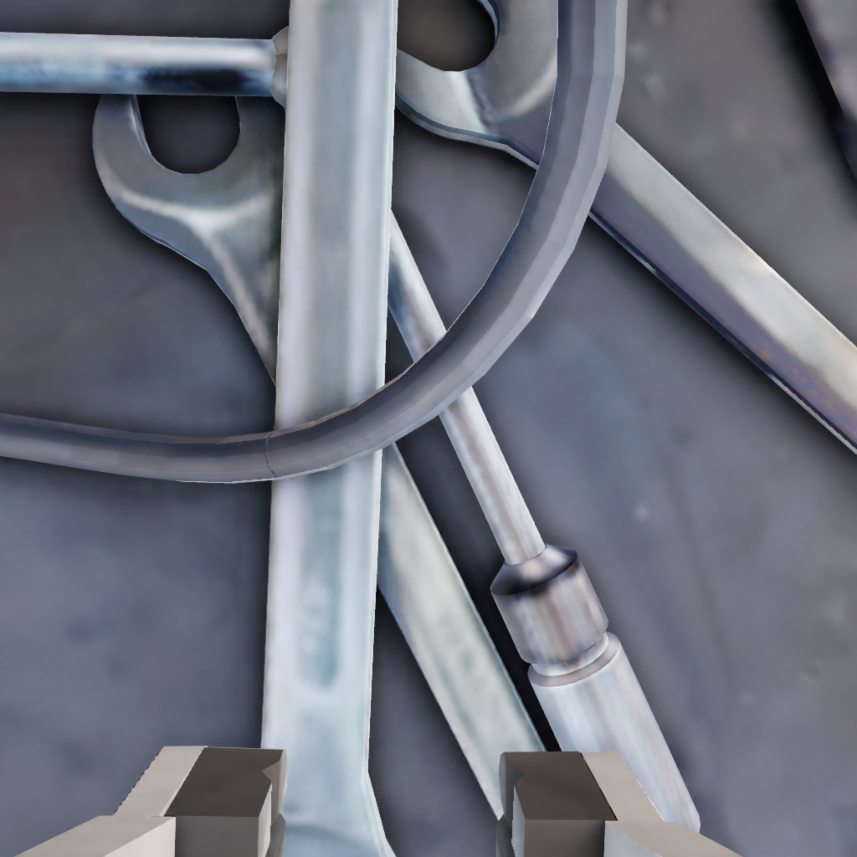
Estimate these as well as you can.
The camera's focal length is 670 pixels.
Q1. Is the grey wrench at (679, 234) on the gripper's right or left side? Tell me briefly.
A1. Pretty sure it's right.

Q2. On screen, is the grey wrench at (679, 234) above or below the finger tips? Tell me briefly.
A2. The grey wrench at (679, 234) appears above the finger tips in the photo.

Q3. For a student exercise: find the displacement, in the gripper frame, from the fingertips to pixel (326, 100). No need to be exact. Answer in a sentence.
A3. Head 1 centimetre to the left, 10 centimetres up and 1 centimetre forward.

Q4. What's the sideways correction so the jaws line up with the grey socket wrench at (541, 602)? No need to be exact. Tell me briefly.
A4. 2 centimetres to the right, roughly.

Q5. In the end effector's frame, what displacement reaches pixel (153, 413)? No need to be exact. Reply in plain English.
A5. 4 centimetres to the left, 5 centimetres up and 3 centimetres forward to reach pixel (153, 413).

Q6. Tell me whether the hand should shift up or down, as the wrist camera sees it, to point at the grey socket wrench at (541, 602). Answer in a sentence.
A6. Go up to aim at the grey socket wrench at (541, 602).

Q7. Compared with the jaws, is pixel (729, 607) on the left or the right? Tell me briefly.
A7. I'd say right.

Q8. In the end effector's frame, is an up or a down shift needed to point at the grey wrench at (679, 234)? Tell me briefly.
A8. It's up.

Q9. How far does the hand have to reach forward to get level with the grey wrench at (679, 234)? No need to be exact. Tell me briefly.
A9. 3 centimetres from the fingertips.

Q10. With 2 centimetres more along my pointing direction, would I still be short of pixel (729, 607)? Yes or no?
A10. Yes.

